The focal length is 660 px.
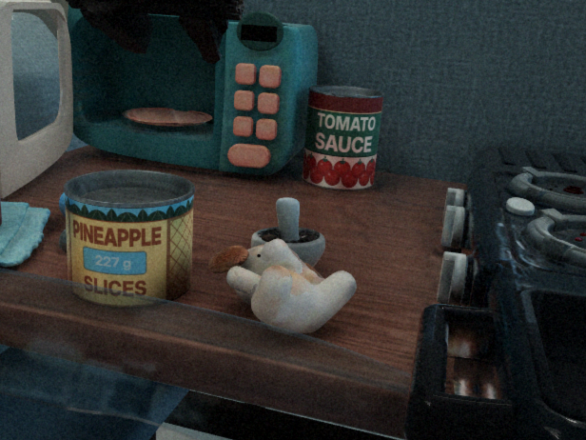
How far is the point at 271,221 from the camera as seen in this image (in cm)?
48.4

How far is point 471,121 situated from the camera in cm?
63.3

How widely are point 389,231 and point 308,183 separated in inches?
5.03

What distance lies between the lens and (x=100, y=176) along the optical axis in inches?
14.44

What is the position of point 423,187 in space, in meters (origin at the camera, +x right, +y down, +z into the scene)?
(0.122, -0.030, 0.613)

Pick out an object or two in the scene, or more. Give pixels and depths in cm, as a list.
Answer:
- can (338, 118): 55.7 cm
- plate (177, 117): 64.9 cm

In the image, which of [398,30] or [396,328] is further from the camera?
[398,30]

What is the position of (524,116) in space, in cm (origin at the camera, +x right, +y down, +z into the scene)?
(21.7, -9.7, 61.9)

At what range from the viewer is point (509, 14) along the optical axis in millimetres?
598

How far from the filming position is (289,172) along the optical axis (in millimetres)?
625

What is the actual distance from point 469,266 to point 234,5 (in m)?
0.182

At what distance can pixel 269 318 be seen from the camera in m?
0.302

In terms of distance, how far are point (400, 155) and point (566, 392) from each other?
0.421 metres

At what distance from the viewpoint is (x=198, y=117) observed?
657 millimetres

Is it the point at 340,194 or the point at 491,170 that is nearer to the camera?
the point at 491,170

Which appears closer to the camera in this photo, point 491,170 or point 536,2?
point 491,170

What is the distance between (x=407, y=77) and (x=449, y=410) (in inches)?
18.83

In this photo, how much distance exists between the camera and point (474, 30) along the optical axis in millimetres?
610
